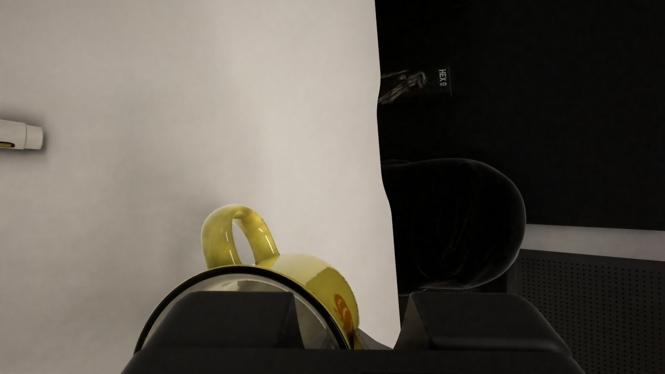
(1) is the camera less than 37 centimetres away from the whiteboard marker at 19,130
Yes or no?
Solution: yes
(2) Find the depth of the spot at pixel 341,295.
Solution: 15.6 centimetres
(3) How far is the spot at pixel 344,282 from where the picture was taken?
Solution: 17.9 centimetres
